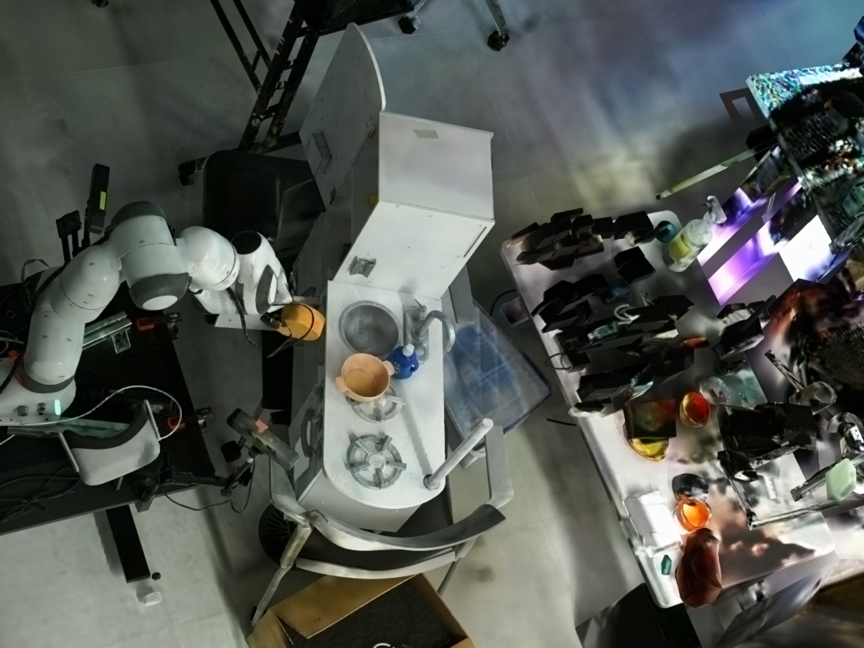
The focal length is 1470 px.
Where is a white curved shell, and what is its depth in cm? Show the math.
Location: (93, 453)
Opposite edges: (70, 461), (157, 428)
Size in the image = sqrt((157 - 70)**2 + (461 - 428)**2) = 93 px
True size ~ 20.6 cm
Depth = focal length * true size / size in the image = 1470 * 20.6 / 93 = 325.6 cm
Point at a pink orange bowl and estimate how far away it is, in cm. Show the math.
Location: (370, 380)
Opposite edges: (342, 365), (387, 388)
Size in the image = sqrt((387 - 342)**2 + (388 - 365)**2) = 51 px
True size ~ 12.0 cm
Depth = focal length * true size / size in the image = 1470 * 12.0 / 51 = 345.9 cm
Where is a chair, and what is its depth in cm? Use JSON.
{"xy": [327, 547], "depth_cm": 379.5}
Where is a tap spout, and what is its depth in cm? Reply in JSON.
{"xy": [452, 335], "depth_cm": 351.7}
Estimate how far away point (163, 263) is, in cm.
281.9
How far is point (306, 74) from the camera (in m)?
5.024
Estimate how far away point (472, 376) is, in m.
4.540
